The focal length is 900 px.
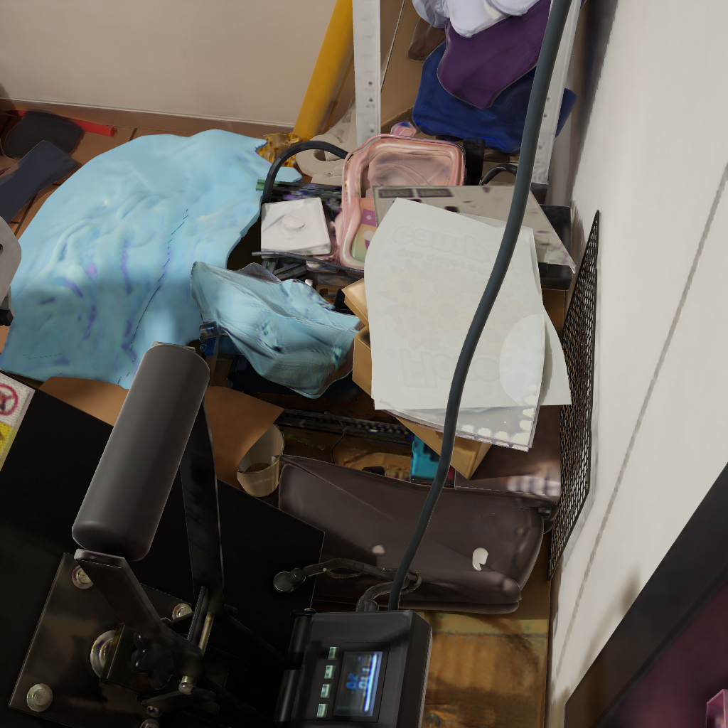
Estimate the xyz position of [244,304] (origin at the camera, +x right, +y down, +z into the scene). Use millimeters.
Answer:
(-150, -74, 1123)

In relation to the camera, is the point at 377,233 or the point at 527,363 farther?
the point at 377,233

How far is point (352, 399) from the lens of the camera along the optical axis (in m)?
1.159

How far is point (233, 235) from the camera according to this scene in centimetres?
125.9

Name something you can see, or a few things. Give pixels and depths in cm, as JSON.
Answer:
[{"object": "light blue cloth", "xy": [63, 296], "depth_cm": 126.5}, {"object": "black wire grid rack", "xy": [589, 444], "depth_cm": 89.8}, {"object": "white square box", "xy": [300, 232], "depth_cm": 130.4}]

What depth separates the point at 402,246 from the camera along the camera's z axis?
107.1 cm

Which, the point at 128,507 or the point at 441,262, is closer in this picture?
the point at 128,507

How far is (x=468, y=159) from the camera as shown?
4.332ft

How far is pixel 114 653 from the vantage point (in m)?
0.721

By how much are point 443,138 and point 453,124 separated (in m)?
0.051

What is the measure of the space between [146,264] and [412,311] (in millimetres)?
468

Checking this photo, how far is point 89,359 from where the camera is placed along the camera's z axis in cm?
123.5

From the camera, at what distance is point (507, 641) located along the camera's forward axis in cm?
103.9

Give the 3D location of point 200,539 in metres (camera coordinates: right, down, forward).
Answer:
(-0.110, 0.118, 0.603)

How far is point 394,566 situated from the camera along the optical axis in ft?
3.325

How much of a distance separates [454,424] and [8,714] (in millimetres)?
407

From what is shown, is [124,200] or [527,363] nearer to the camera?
[527,363]

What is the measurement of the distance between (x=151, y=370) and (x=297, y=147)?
3.086ft
